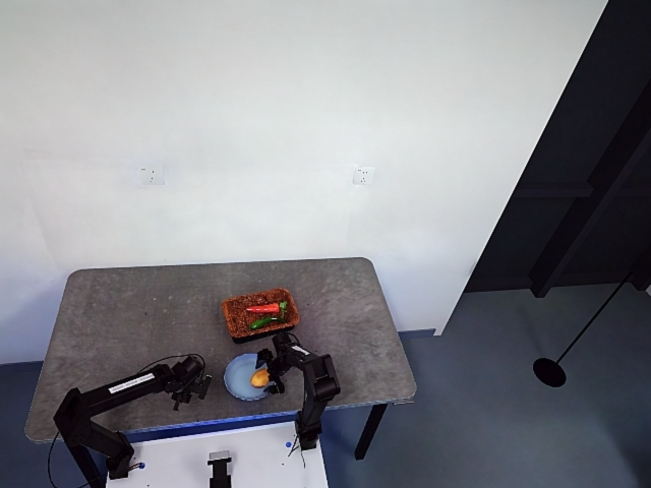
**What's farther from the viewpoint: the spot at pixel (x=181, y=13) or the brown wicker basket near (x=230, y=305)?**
The brown wicker basket near (x=230, y=305).

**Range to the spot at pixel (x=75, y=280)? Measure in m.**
Roughly 1.97 meters.

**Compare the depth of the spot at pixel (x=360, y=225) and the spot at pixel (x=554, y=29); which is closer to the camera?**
The spot at pixel (x=554, y=29).

